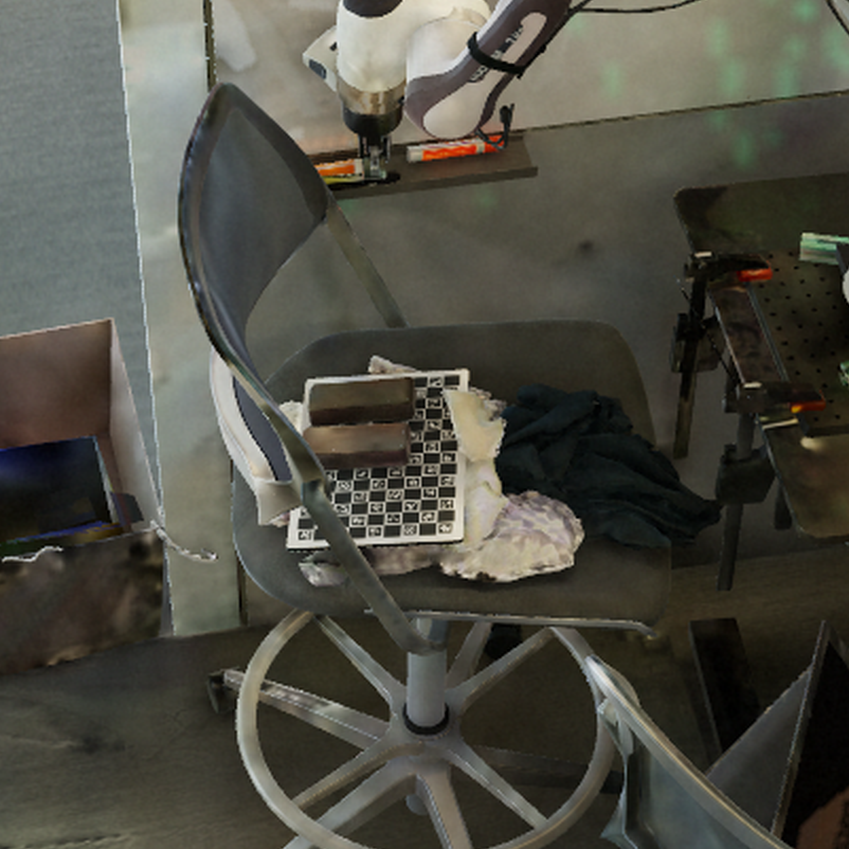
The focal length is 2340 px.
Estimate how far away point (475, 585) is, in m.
2.64
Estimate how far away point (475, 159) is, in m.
2.98
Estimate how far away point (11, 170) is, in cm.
441.7
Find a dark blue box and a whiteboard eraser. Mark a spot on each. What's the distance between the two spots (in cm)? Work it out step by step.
Dark blue box: pixel (41, 492), depth ≈ 356.4 cm
Whiteboard eraser: pixel (380, 401), depth ≈ 278.9 cm
Offset across the image ≈ 50.3 cm
Depth offset = 356.4 − 278.9 = 77.5 cm
Straight-line distance = √(offset across the image² + depth offset²) = √(50.3² + 77.5²) = 92.4 cm
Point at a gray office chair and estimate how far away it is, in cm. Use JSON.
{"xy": [223, 236], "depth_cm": 261.3}
